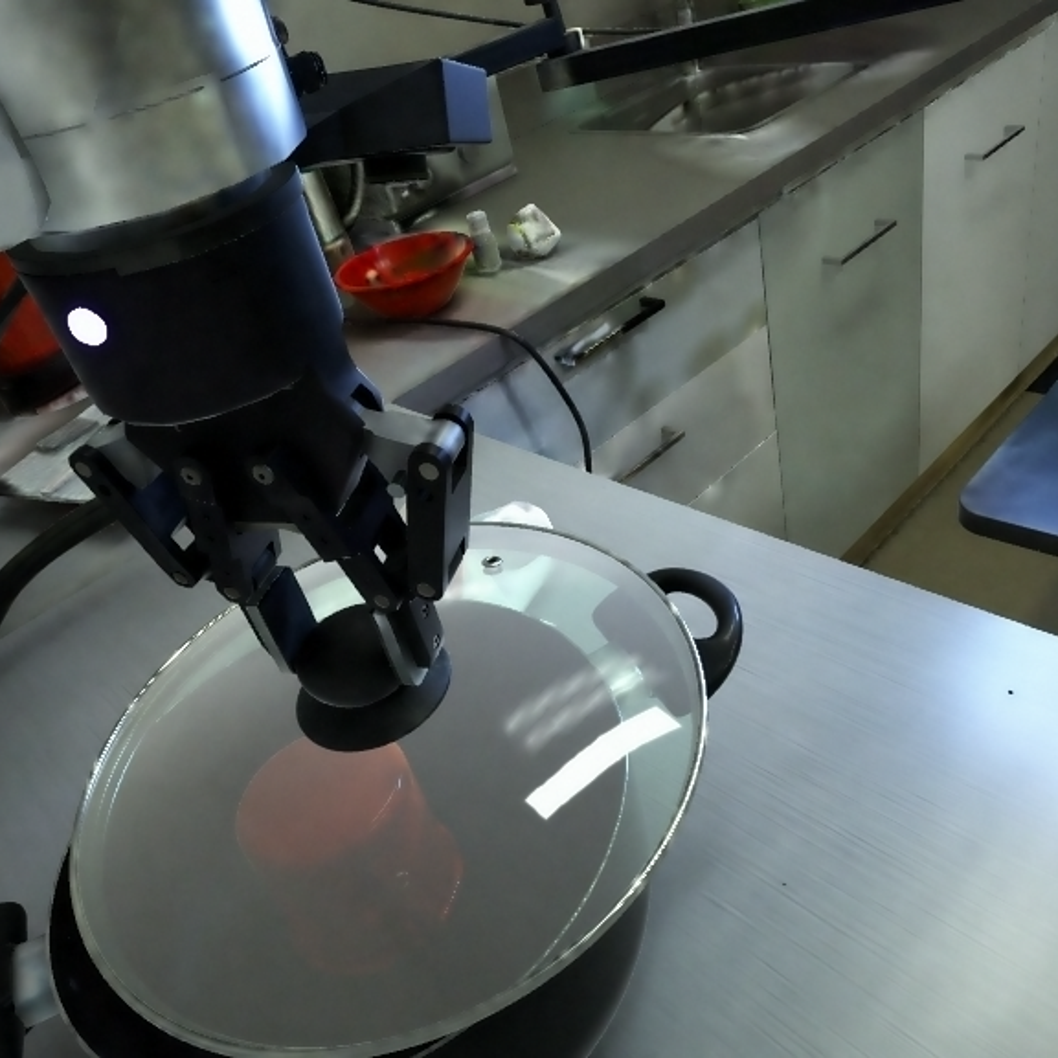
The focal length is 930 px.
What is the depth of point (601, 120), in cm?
170.8
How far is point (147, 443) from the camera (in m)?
0.285
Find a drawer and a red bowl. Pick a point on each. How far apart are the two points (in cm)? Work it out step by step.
Drawer: at (625, 346), depth ≈ 118.4 cm
Red bowl: at (417, 267), depth ≈ 115.6 cm
Offset in the image plane ≈ 27.5 cm
Depth offset = 118.4 − 115.6 = 2.8 cm
Straight-line distance = √(offset in the image plane² + depth offset²) = √(27.5² + 2.8²) = 27.6 cm
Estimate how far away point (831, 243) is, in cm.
145.0
